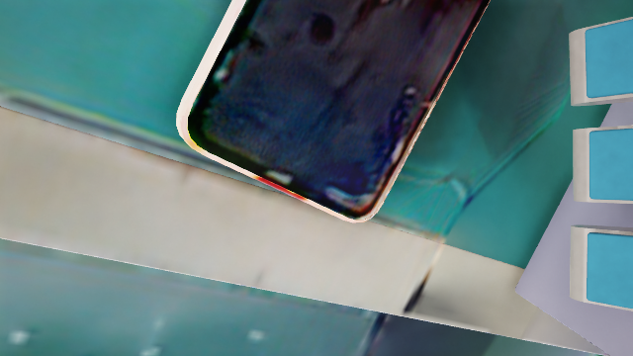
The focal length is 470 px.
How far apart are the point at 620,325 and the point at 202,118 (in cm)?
18.3

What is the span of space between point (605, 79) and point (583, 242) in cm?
5.2

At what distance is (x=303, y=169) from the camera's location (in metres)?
0.148

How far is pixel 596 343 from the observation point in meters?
0.197

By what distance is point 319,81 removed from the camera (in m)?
0.143

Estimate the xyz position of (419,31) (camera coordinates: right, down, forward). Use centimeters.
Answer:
(3.4, -4.8, 15.4)

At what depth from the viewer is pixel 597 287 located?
0.488 ft

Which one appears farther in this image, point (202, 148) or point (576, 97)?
point (576, 97)

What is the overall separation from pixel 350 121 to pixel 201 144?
48mm

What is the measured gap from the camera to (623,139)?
0.144 m

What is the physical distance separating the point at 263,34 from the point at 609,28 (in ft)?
0.349

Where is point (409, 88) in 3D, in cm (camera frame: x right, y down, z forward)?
(3.1, -3.0, 15.8)

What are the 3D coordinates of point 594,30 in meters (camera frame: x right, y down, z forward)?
(0.088, -0.047, 0.149)

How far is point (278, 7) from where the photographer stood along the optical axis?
0.132 meters

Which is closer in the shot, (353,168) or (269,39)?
(269,39)

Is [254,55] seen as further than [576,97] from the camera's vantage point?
No

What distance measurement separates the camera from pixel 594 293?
0.490 feet

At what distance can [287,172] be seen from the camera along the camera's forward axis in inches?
5.74

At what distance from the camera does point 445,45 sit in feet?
0.524

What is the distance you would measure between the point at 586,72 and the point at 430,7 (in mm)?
54

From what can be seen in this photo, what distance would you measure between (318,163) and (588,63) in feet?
0.301
